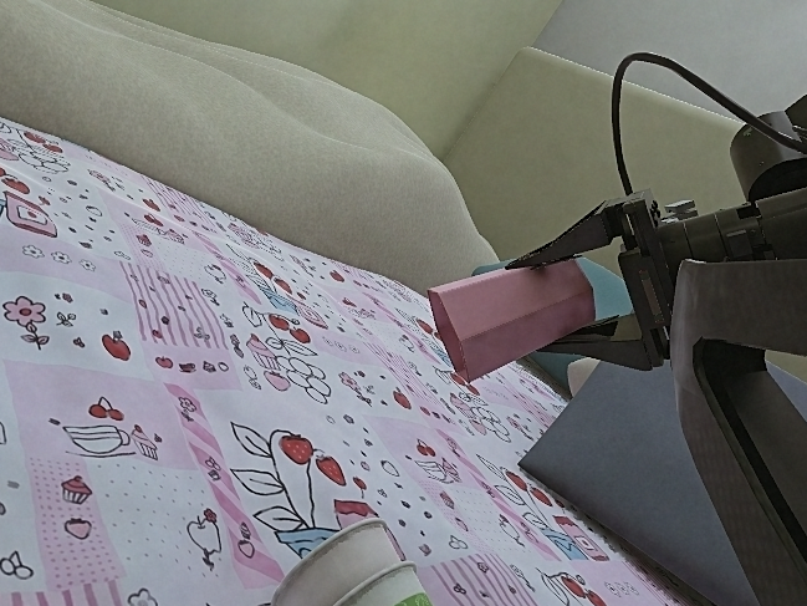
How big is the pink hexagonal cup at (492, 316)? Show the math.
Actual size ≈ 11.2 cm
Edges: (441, 339), (585, 275)
Size in the image = √((585 - 441)² + (339 - 275)²) = 158 px
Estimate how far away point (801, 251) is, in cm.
40.4
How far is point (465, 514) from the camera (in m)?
0.609
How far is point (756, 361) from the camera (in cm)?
8.4
